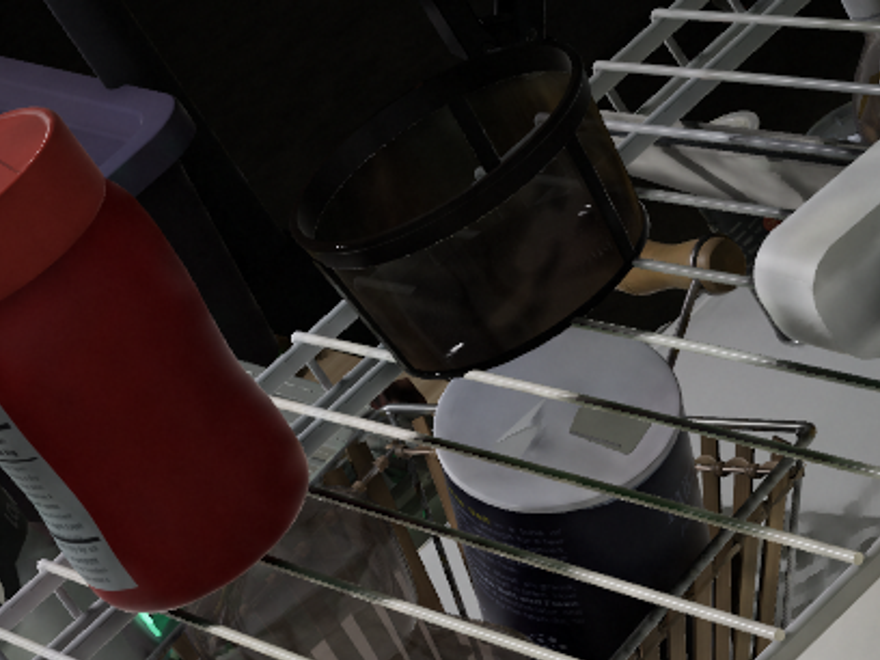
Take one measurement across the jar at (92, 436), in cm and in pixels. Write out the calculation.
True span ≈ 6.5 cm
Edges: (21, 489), (224, 338)
Span in the image = √((224 − 21)² + (489 − 338)²) = 253 px
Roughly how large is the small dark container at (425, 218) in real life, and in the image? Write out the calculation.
True span ≈ 8.3 cm
Edges: (341, 297), (610, 136)
Span in the image = √((610 − 341)² + (297 − 136)²) = 313 px
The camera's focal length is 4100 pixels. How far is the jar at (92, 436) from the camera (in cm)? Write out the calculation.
Distance = focal length × true span / span in the image = 4100 × 6.5 / 253 = 105.3 cm
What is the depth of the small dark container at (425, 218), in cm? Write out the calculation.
Distance = focal length × true span / span in the image = 4100 × 8.3 / 313 = 108.7 cm
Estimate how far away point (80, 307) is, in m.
1.018
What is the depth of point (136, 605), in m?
1.066
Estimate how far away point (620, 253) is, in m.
1.086
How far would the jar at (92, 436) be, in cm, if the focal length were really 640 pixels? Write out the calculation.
Distance = focal length × true span / span in the image = 640 × 6.5 / 253 = 16.4 cm
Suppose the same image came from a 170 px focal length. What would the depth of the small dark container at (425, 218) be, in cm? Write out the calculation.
Distance = focal length × true span / span in the image = 170 × 8.3 / 313 = 4.5 cm
